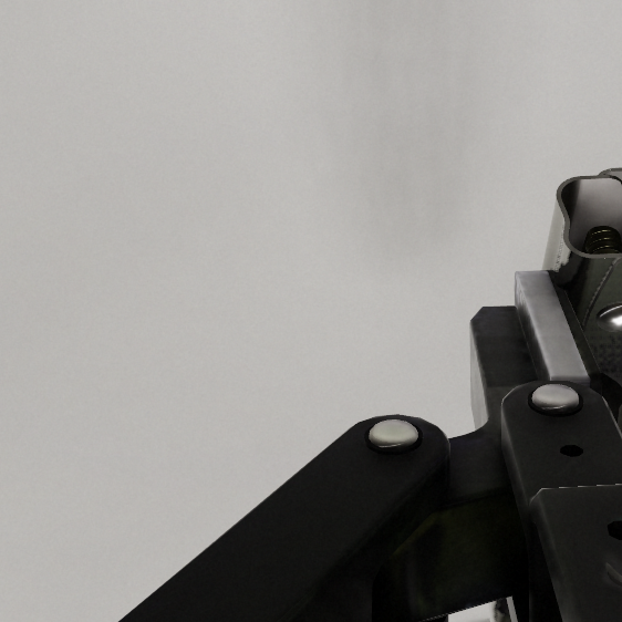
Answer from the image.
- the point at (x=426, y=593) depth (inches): 4.7
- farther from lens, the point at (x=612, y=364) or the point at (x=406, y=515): point at (x=612, y=364)
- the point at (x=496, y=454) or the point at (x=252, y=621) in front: point at (x=252, y=621)
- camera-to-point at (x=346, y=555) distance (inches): 4.0
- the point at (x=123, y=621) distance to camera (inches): 3.7
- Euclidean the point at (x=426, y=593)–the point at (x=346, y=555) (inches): 0.9
